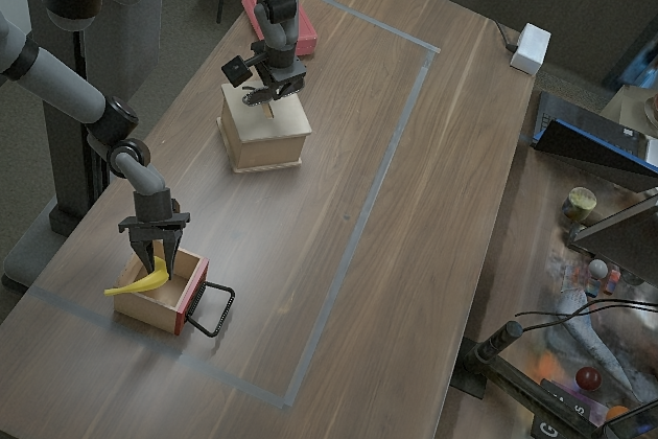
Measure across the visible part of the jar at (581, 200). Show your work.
Actual size ≈ 8.9 cm
Edge pixels: (568, 218), (589, 190)
Size in the image = √((589 - 568)² + (218 - 190)²) = 35 px
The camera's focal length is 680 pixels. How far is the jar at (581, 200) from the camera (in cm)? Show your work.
Depth = focal length × actual size / size in the image = 680 × 8.9 / 35 = 172.9 cm
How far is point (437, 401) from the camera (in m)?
1.222
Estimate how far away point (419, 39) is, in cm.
176.7
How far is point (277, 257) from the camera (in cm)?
131.2
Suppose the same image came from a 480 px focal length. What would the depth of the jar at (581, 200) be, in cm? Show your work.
Depth = focal length × actual size / size in the image = 480 × 8.9 / 35 = 122.1 cm
